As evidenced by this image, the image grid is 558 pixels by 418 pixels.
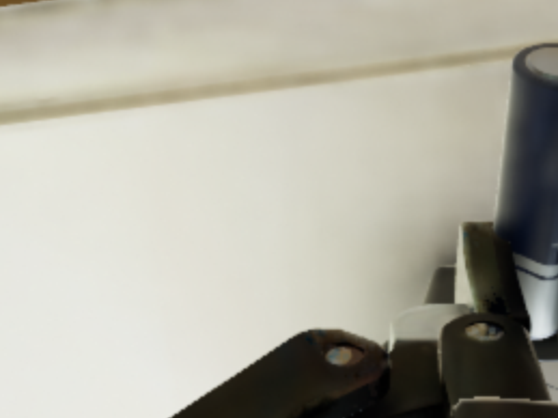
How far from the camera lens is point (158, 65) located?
24.5cm

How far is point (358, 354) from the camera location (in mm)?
124

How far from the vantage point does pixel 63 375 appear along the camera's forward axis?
1.015 feet

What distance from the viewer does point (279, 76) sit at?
0.795ft

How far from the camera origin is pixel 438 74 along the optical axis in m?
0.23

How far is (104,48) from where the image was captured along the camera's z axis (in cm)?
24.5

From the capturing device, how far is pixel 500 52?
232 mm

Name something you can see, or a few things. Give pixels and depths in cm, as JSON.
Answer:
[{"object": "large battery", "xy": [552, 214], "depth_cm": 15.2}]

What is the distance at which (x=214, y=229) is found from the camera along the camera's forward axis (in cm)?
27.0

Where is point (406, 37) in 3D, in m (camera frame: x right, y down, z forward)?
(0.030, -0.040, 0.234)

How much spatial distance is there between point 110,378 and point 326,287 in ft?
0.25

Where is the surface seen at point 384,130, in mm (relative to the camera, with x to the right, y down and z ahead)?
(26, -19, 246)
